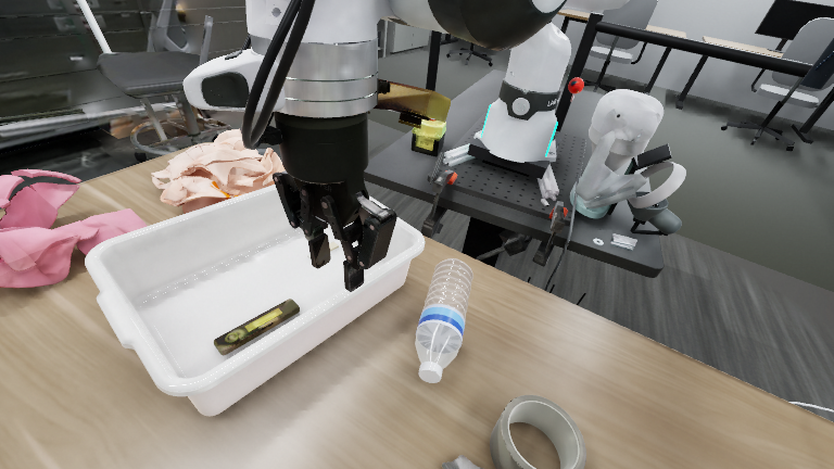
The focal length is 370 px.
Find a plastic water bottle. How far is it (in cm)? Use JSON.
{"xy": [431, 341], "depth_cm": 45.5}
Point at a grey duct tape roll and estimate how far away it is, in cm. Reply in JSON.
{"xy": [575, 457], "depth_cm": 37.9}
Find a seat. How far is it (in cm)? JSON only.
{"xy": [169, 79], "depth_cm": 155.9}
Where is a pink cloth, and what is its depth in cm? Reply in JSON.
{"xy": [32, 210], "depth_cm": 55.5}
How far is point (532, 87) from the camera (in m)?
0.701
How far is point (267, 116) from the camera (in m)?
0.206
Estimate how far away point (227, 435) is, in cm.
39.1
